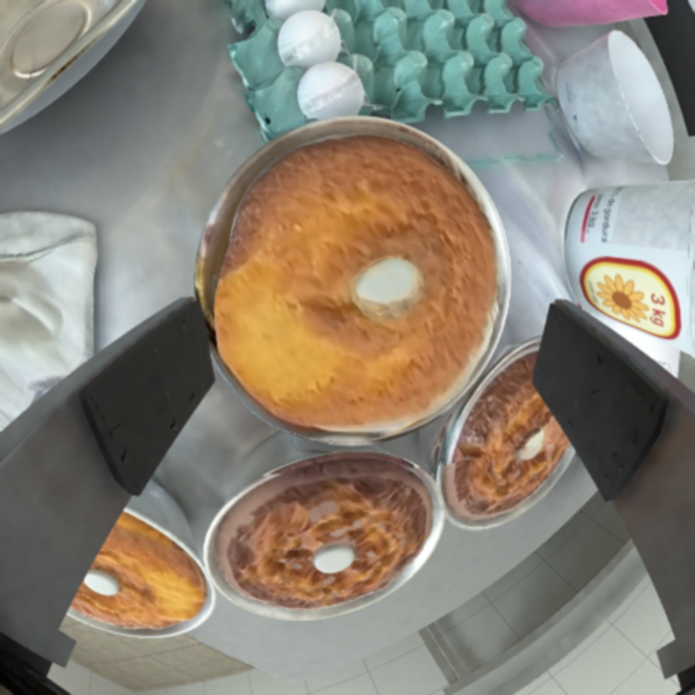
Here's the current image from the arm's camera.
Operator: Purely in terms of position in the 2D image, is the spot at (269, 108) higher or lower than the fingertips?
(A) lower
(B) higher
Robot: (B)
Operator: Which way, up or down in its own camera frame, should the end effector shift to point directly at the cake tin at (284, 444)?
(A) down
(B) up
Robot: (A)
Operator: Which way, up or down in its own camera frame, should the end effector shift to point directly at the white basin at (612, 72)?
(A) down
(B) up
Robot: (B)
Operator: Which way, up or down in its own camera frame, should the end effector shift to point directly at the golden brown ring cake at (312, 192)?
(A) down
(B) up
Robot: (B)
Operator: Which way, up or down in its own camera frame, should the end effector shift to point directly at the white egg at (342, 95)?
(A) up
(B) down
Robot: (A)
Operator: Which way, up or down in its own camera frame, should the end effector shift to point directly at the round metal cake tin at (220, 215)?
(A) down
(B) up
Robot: (B)
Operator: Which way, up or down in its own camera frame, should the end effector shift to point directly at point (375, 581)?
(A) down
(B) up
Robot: (A)
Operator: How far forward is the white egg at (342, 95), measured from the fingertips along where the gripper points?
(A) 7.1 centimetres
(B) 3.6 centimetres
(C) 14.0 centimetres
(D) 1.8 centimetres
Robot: (C)
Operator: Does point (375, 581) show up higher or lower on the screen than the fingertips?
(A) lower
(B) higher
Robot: (A)
